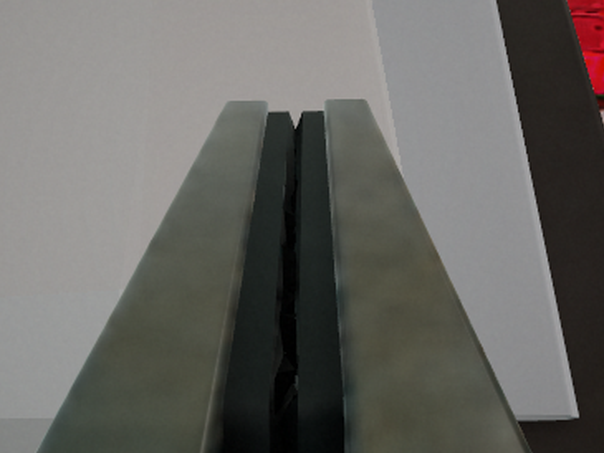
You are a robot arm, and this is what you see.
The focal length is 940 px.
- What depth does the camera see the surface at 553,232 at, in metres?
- 0.134 m
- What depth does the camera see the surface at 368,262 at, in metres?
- 0.052 m
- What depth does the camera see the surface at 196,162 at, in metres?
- 0.070 m
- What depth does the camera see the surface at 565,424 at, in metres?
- 0.116 m
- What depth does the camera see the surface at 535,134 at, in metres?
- 0.146 m
